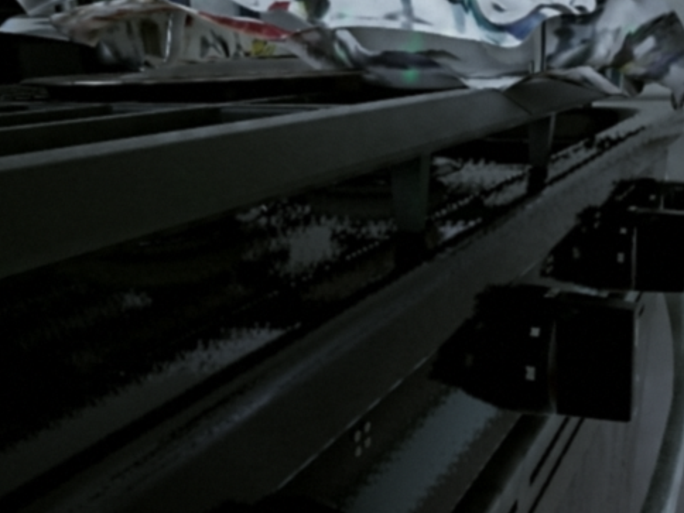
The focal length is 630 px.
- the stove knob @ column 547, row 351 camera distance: 227 millimeters
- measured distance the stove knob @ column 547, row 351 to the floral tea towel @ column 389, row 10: 132 millimeters
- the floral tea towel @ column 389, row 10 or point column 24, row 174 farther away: the floral tea towel @ column 389, row 10
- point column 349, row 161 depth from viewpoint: 130 millimeters
